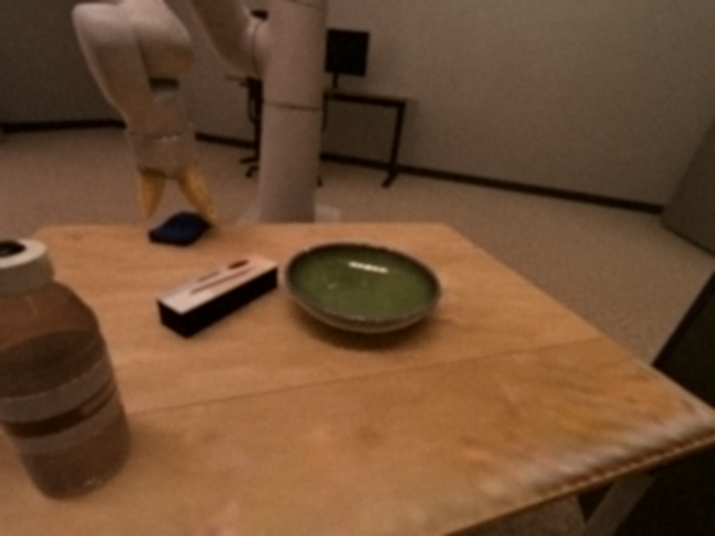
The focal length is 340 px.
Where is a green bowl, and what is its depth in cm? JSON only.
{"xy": [317, 274], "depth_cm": 50.0}
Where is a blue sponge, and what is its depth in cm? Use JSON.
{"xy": [173, 233], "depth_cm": 56.6}
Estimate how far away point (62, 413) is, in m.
0.20
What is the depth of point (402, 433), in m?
0.30
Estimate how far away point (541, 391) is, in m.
0.36
